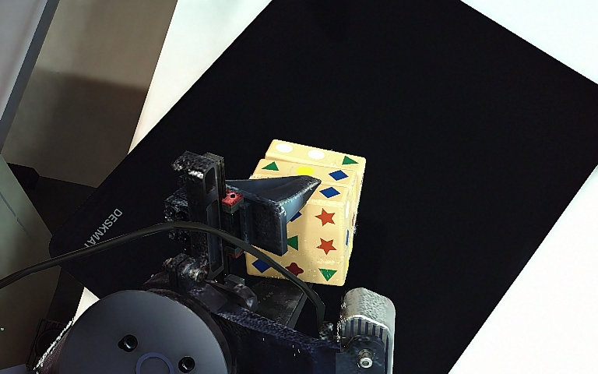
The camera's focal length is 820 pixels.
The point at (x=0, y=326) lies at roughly 106 centimeters from the camera.
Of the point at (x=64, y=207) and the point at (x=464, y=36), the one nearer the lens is the point at (x=464, y=36).
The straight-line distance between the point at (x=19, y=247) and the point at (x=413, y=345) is 67 centimeters.
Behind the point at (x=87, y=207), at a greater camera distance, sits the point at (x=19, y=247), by 46 centimeters.
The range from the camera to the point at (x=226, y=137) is 63 centimeters.
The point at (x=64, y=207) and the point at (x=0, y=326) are 26 centimeters apart.
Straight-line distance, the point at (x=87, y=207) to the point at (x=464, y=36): 32 centimeters.
